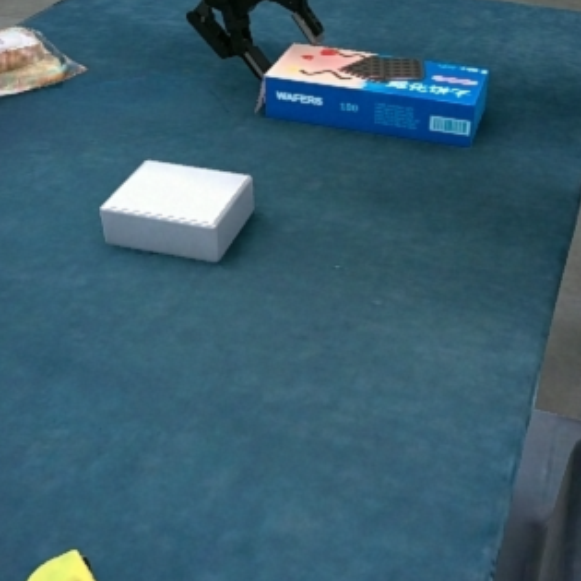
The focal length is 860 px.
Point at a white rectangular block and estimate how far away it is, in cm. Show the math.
Location: (200, 231)
Edge pixels: (107, 199), (246, 220)
Size in pixels = √((246 - 107)² + (220 - 199)²) = 141 px
Physical size ≈ 11.0 cm
Distance from the camera = focal length × physical size / size in pixels = 860 × 11.0 / 141 = 67.1 cm
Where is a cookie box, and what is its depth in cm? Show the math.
Location: (395, 102)
Edge pixels: (262, 79), (484, 109)
Size in pixels = √((484 - 262)² + (109 - 79)²) = 224 px
Physical size ≈ 22.2 cm
Distance from the camera = focal length × physical size / size in pixels = 860 × 22.2 / 224 = 85.2 cm
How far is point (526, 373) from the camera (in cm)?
57.7
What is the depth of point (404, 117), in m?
0.84
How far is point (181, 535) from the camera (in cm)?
46.2
